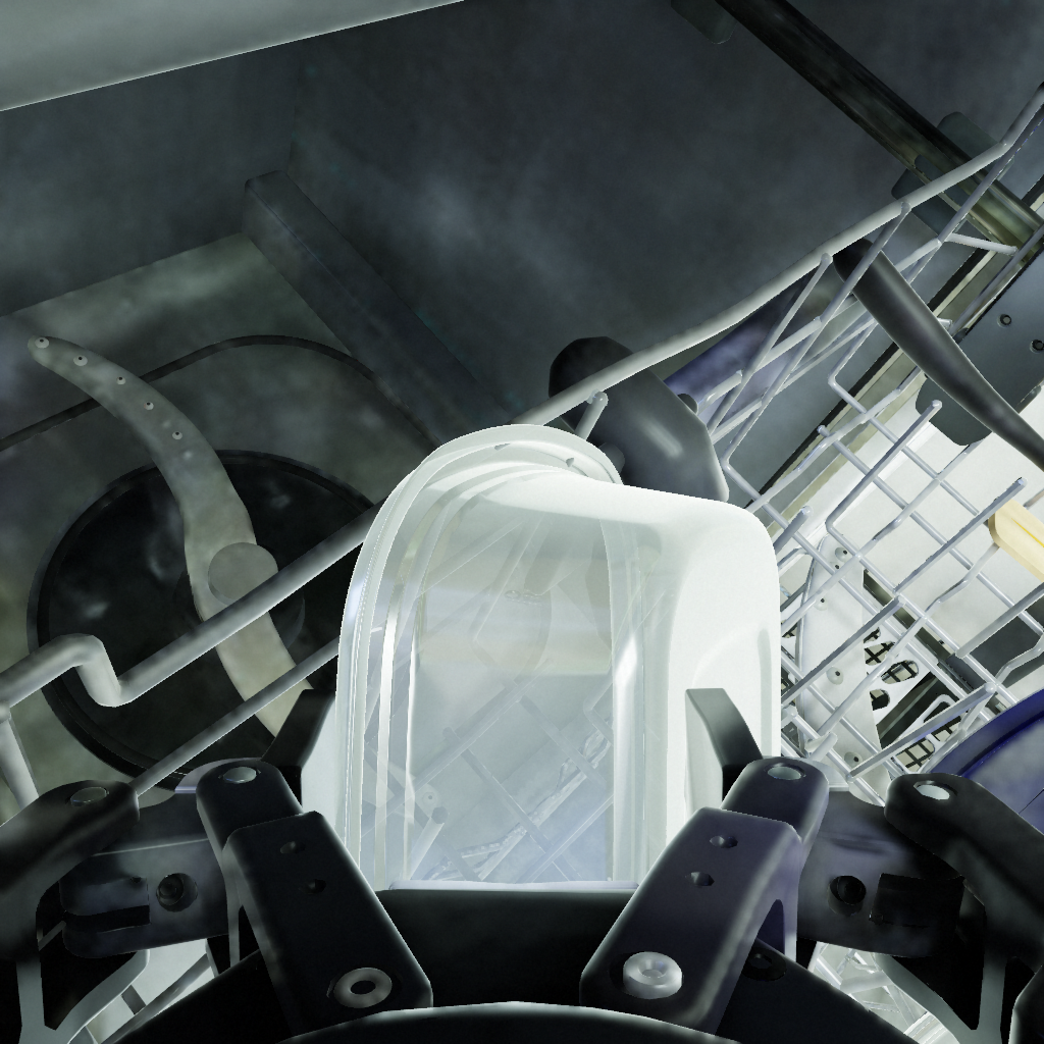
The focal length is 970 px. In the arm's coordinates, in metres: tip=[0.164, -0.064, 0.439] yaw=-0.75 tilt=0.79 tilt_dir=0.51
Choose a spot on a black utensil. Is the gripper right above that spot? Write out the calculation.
Black utensil: pixel (920, 338)
Spot straight below the gripper: (277, 1009)
Offset right in the picture ≈ 0.189 m
Offset up in the picture ≈ 0.206 m
Picture right, in the arm's axes = (cos(yaw), sin(yaw)) = (cos(-0.75), sin(-0.75)) = (0.732, -0.682)
Picture up, in the arm's axes = (-sin(yaw), cos(yaw)) = (0.682, 0.732)
Move = offset right × picture right + offset up × picture up = 0.189 × (0.732, -0.682) + 0.206 × (0.682, 0.732) = (0.279, 0.022) m
Target = tip + move = (0.164, -0.064) + (0.279, 0.022) = (0.443, -0.042) m
Distance to move = √(0.279² + 0.022²) = 0.280 m
Lined up (within 0.02 m)? 0.280 ≥ 0.02, so no
